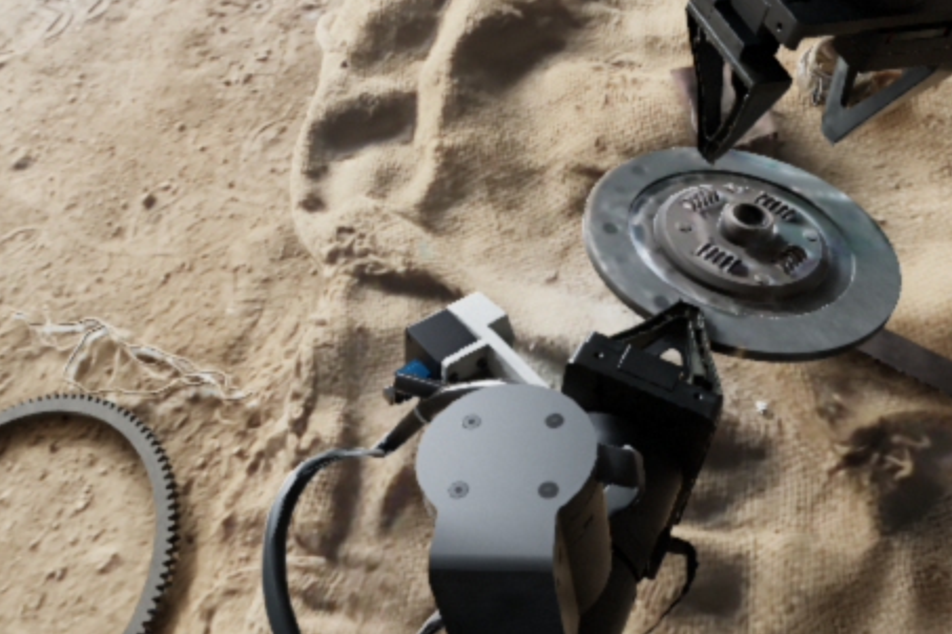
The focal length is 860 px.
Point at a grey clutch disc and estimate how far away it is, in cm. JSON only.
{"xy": [793, 299], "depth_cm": 45.9}
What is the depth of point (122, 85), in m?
0.818
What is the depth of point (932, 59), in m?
0.375
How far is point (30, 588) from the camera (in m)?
0.579
